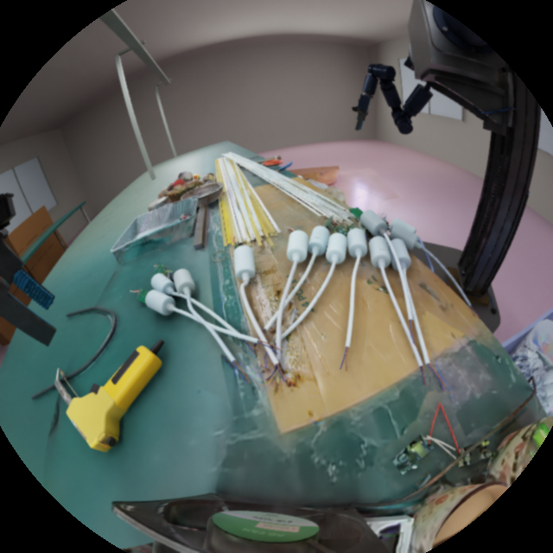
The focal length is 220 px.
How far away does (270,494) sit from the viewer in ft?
0.363

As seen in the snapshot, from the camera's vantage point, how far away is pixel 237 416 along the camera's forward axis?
0.169 meters

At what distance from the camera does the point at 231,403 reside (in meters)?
0.179

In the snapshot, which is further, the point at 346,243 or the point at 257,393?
the point at 346,243

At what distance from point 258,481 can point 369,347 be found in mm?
165

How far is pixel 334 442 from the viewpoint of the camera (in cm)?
13.8

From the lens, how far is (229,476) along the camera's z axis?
0.411 ft

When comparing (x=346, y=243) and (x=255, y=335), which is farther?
(x=346, y=243)

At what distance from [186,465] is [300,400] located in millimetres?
128

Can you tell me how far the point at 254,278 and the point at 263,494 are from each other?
0.261m

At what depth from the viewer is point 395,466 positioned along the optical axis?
109mm

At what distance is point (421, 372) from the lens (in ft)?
0.537

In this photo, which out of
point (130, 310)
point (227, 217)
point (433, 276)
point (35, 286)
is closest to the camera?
point (35, 286)

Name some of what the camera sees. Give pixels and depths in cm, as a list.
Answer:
- white socket (315, 248): 30.2 cm
- circuit board (410, 458): 10.8 cm
- black cord (102, 348): 24.0 cm

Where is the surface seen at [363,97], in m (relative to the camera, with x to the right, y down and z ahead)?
(0.357, -0.738, 0.624)

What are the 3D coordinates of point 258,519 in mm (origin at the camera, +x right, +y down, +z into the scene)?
(-11, 144, 69)

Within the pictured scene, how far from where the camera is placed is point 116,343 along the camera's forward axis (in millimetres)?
251

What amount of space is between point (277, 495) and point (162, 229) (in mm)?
470
